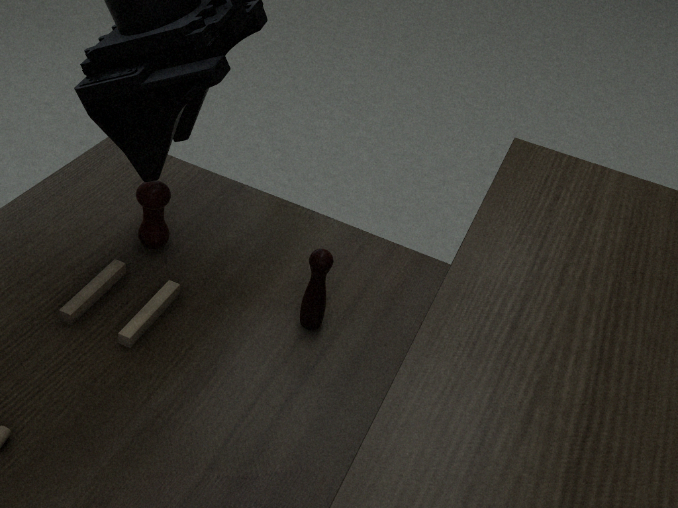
[request] How far into the scene is the wooden rectangular block at (139, 327), counting from the camera?
[reply] Somewhere near 56 cm.
[request] How far into the scene is the dark red knobbed cylinder at (159, 197), counting from the camera?
[reply] Somewhere near 61 cm.
[request] How far into the scene is the surface at (532, 219), counting from the camera?
[reply] Somewhere near 52 cm.
[request] How far into the scene is the surface at (490, 427), counting from the camera?
[reply] Somewhere near 37 cm.
[request] How far into the scene is the surface at (202, 362), counting from the camera?
[reply] Somewhere near 56 cm.
